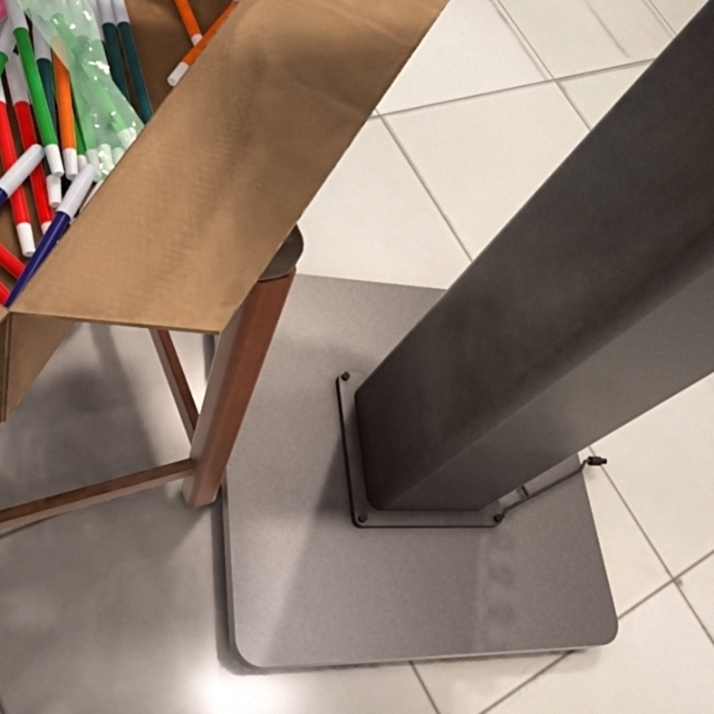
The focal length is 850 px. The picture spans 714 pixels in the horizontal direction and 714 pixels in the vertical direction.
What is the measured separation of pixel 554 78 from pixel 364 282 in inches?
27.17

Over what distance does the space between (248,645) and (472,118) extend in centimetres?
95.2

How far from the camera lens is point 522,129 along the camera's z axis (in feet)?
4.831

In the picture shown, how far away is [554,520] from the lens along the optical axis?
108.1 cm

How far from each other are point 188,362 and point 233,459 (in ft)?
0.496

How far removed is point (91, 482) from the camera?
3.026 feet

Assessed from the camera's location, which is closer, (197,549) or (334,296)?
(197,549)

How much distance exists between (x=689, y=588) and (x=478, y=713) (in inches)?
14.94

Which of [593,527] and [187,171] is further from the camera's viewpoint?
[593,527]

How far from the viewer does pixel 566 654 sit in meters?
1.049

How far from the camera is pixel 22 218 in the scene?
1.568 ft

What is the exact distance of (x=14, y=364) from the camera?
38.8 centimetres

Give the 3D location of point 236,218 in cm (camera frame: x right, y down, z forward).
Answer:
(-5.5, -6.3, 38.5)

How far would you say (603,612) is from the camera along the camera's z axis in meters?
1.046

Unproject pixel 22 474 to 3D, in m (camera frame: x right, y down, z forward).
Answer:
(-0.361, 0.126, 0.898)

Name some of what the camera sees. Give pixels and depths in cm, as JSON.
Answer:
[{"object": "translucent green wrapper", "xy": [66, 1], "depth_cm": 53.0}]

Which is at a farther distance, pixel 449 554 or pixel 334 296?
pixel 334 296

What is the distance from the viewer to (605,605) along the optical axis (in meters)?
1.053
